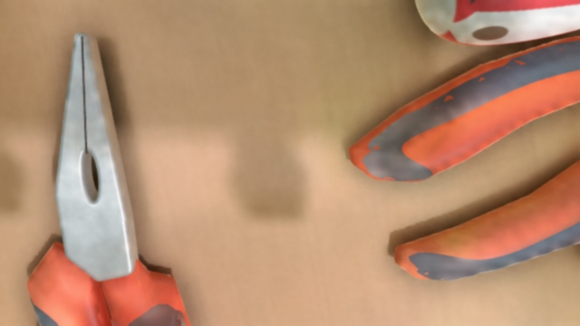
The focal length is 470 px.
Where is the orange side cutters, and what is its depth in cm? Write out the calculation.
Pixel: (439, 138)
Edges: (454, 78), (489, 145)
Span in pixels = sqrt((489 - 454)**2 + (145 - 78)**2) = 76 px
Real span ~ 2.2 cm
Depth = focal length * real span / span in pixels = 470 * 2.2 / 76 = 13.6 cm
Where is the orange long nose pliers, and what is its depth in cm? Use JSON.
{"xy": [110, 210], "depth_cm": 13.5}
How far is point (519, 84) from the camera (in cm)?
13.3
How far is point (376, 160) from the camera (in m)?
0.137
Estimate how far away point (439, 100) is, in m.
0.136
